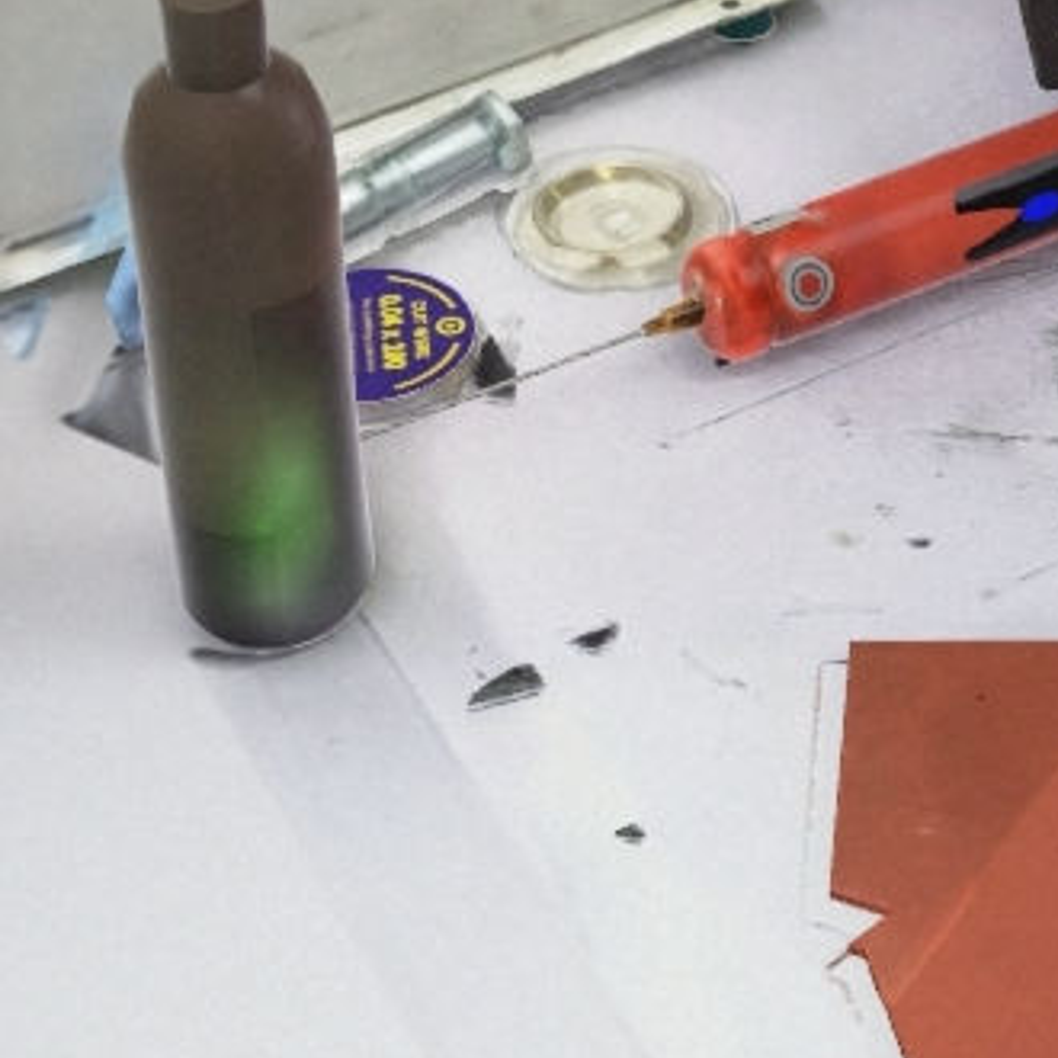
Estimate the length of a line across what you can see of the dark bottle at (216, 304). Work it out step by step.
Physical size ~ 4.1 cm
Edges: (141, 314), (346, 289)
Size in pixels = sqrt((346 - 141)**2 + (314 - 289)**2) = 207 px
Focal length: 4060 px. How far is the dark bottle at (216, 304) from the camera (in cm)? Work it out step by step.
Distance from the camera = focal length * physical size / size in pixels = 4060 * 4.1 / 207 = 80.4 cm
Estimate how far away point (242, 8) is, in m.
0.779
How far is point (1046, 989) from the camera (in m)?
0.778
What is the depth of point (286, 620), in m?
0.850
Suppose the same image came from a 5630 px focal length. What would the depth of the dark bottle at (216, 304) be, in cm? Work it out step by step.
Distance from the camera = focal length * physical size / size in pixels = 5630 * 4.1 / 207 = 111.5 cm
